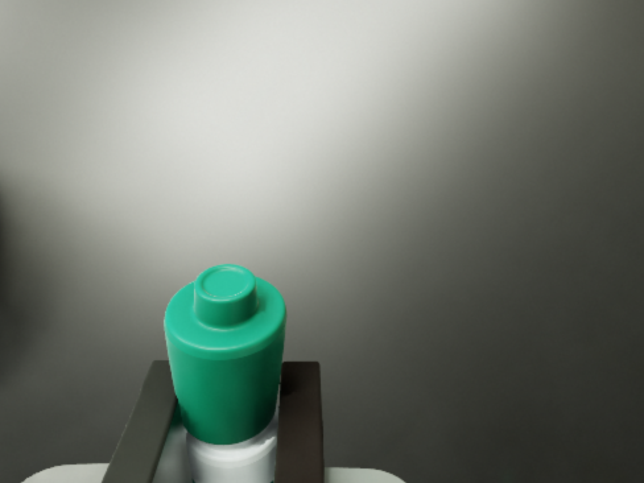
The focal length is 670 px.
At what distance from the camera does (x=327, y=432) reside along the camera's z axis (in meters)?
0.286

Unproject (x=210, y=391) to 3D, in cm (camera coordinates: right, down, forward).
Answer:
(-1.6, 2.2, 9.9)

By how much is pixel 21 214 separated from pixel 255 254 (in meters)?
0.114

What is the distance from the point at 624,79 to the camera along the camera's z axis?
28.7 cm

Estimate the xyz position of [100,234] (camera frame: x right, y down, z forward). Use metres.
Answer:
(-0.102, -0.003, 0.307)

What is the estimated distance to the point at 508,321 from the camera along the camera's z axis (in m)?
0.282

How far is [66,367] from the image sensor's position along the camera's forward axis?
30.2 centimetres

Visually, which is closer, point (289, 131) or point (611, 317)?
point (611, 317)

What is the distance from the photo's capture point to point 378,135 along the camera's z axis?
0.297 metres

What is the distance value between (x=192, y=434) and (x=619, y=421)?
22.0cm

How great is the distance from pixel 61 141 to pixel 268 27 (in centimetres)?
11.1

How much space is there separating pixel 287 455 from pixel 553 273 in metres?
0.215

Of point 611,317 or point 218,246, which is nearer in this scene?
point 611,317

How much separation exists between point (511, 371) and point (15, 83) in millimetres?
264

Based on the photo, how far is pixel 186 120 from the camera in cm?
30.8

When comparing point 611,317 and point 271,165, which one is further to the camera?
point 271,165

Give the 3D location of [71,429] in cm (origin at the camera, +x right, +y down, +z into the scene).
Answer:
(-11.2, 8.4, 29.9)

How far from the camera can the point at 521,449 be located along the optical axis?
276mm

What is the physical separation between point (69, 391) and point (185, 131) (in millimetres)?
129

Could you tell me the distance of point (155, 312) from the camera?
30.0cm

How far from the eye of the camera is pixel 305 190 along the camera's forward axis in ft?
0.978
